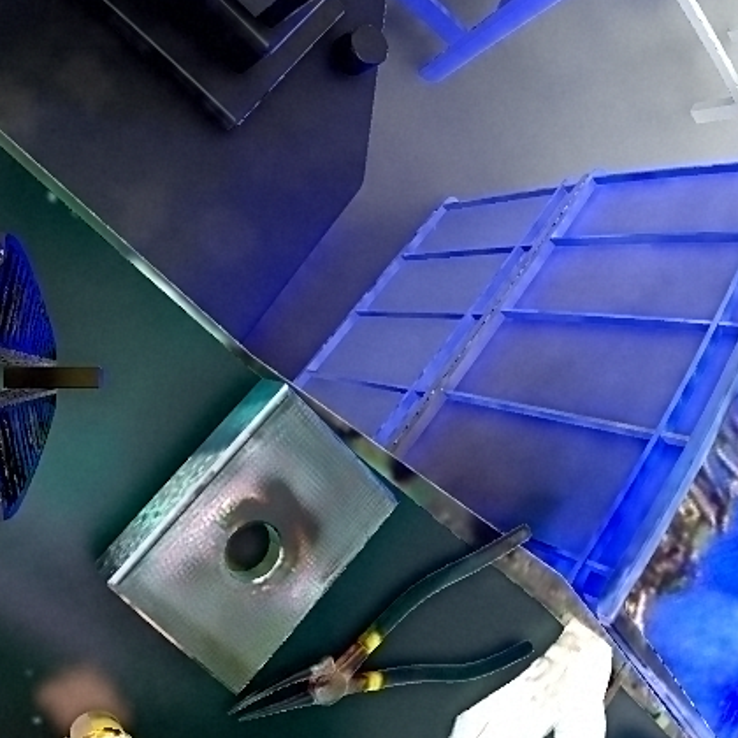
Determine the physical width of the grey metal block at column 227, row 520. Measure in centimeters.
10.3 centimeters
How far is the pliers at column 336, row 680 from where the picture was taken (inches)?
12.6 inches
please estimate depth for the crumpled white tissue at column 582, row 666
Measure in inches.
16.0 inches
